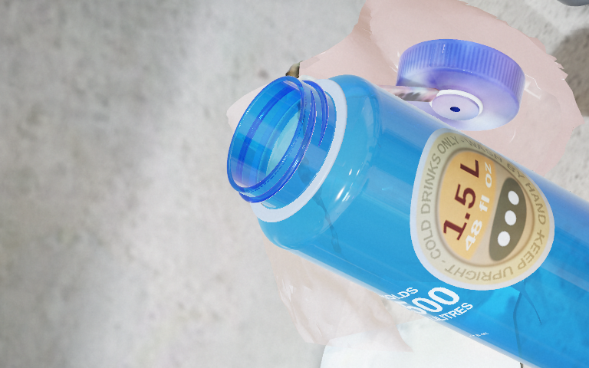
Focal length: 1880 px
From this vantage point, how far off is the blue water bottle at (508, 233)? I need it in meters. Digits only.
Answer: 0.92
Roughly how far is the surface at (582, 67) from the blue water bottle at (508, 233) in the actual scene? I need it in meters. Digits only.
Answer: 0.30
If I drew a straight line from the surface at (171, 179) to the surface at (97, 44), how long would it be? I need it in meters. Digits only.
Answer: 0.10
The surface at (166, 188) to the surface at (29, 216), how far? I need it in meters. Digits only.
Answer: 0.10
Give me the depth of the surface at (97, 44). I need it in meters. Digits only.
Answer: 1.23
